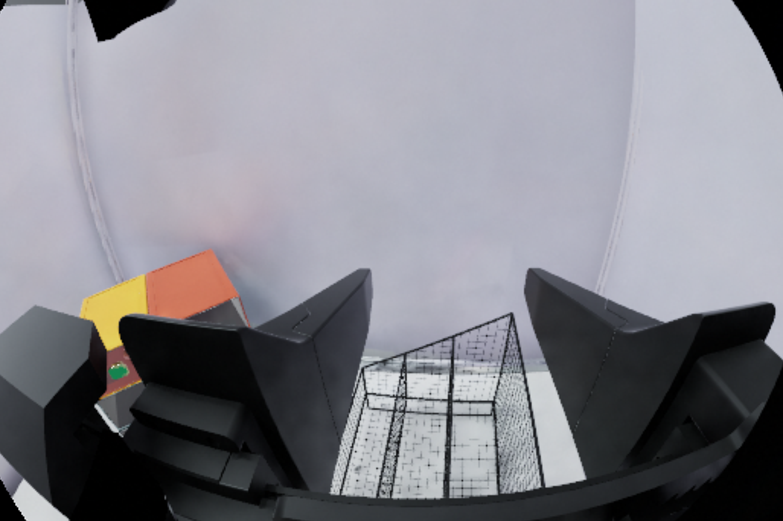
left or right of the gripper, the point at (672,218)? Use a full sentence.
Answer: The side of the gripper that the point at (672,218) is on is the right.
Relative to the gripper's current aim, how far over and up or down is the point at (742,79)? Use a full sentence.
Answer: Aligning the claw with the point at (742,79) in the gripper's frame takes 34.5 centimetres to the right and 13.8 centimetres up.
how far till the fingertips are even with the point at (742,79)
Use a full sentence.
Answer: The fingertips would draw level with the point at (742,79) after a forward move of 17.0 centimetres.
how much further does the gripper need to advance to be level with the point at (672,218)
Use a full sentence.
Answer: Along where the gripper points, the separation between its tips and the point at (672,218) is 27.3 centimetres.
